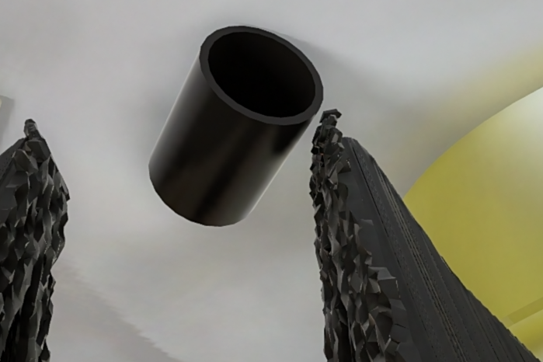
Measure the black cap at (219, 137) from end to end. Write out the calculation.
Physical size ≈ 3.0 cm
Opposite edges: (172, 210), (285, 39)
Apparent size = √((285 − 172)² + (210 − 39)²) = 205 px
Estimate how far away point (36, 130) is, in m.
0.102
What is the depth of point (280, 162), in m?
0.109
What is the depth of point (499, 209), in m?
0.116
